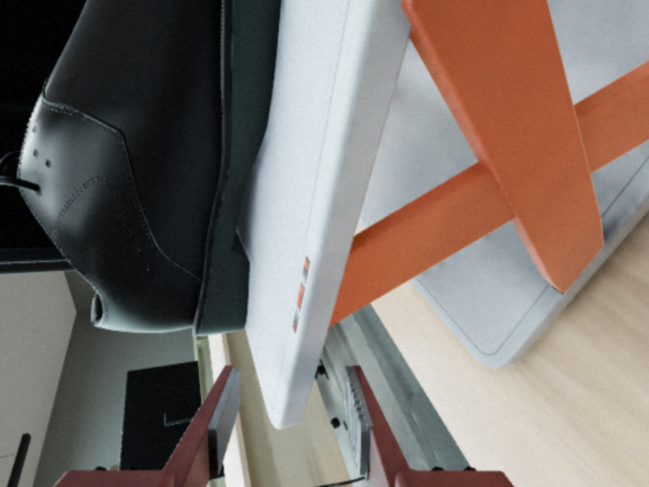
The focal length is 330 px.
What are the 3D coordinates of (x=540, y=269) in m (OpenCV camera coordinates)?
(0.109, 0.014, 0.178)

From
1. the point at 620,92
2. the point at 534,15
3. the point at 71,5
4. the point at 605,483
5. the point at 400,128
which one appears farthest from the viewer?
the point at 71,5

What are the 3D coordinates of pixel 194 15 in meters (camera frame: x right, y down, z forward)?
(-0.046, -0.080, 0.115)

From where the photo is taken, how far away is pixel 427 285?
0.29 meters

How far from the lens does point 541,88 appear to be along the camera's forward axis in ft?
0.33

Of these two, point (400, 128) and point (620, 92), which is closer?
point (620, 92)

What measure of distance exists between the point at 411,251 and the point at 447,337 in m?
0.20

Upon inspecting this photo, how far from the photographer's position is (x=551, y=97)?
0.344 ft

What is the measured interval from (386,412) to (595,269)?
67.10 inches

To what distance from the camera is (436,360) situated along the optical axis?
0.988 feet

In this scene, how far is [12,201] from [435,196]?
190.3 cm

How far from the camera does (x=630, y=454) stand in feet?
0.59

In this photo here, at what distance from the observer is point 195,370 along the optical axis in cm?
162.4

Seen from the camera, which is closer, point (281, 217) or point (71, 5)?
point (281, 217)

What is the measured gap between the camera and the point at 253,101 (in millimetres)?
136

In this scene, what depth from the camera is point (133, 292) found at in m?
0.17

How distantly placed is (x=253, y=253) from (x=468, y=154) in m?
0.17
